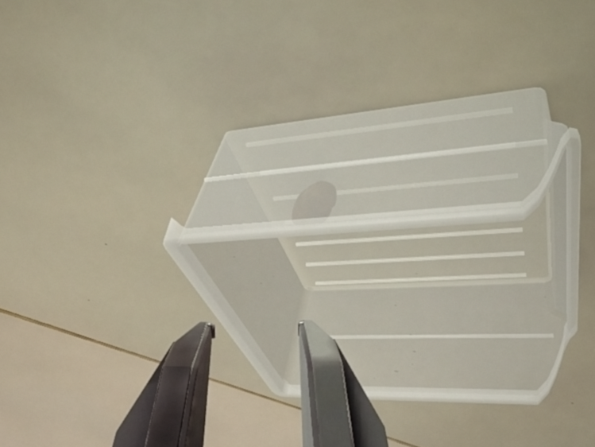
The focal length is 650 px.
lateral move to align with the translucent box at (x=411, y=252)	right by 5 centimetres
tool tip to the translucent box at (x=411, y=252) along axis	6 centimetres
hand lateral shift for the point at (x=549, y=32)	right by 7 centimetres
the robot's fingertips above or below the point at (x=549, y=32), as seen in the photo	below
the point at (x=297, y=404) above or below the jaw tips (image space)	below
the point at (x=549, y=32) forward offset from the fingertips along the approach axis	3 centimetres
